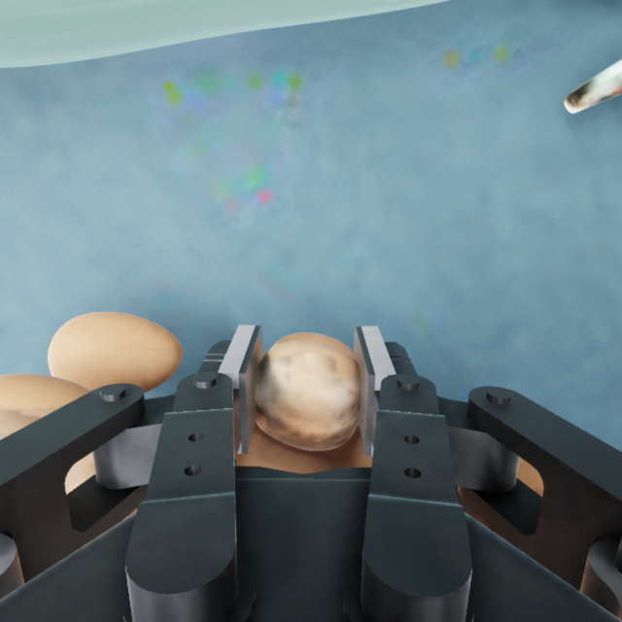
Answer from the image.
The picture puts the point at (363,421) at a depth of 13 centimetres.
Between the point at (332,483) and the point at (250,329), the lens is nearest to the point at (332,483).
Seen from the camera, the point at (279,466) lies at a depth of 14 centimetres.
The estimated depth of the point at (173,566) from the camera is 6 centimetres.
